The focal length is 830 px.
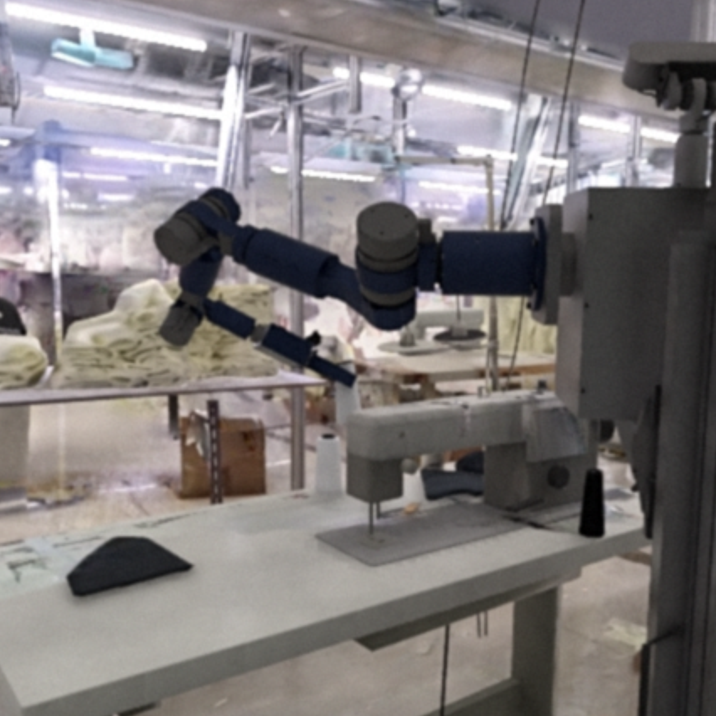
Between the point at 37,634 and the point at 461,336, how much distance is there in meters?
1.064

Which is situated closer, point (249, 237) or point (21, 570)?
point (249, 237)

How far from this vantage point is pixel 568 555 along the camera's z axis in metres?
1.339

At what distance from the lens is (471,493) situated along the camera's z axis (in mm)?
1614

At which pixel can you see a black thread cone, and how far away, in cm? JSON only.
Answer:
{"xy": [597, 528], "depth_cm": 138.2}

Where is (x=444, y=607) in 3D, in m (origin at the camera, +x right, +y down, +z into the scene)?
(0.126, 0.362, 1.197)

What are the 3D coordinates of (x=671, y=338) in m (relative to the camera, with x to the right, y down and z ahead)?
(0.318, -0.020, 0.828)

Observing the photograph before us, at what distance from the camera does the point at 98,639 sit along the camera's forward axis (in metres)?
1.032

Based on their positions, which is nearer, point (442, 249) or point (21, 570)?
point (442, 249)

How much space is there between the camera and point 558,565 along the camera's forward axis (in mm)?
1328

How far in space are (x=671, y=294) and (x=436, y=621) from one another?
2.435 feet

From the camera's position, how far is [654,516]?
0.873 metres

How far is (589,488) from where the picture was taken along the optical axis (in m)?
1.383

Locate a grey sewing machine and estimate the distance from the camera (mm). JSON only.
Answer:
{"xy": [523, 468], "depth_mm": 1495}

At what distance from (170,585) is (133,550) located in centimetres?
13.7

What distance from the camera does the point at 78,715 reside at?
2.997ft

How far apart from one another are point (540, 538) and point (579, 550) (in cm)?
6.7

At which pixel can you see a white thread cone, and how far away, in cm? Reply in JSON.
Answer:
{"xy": [333, 461], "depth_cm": 164.2}

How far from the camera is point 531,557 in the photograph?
4.263 feet

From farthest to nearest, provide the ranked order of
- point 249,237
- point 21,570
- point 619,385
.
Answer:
point 21,570 > point 249,237 > point 619,385
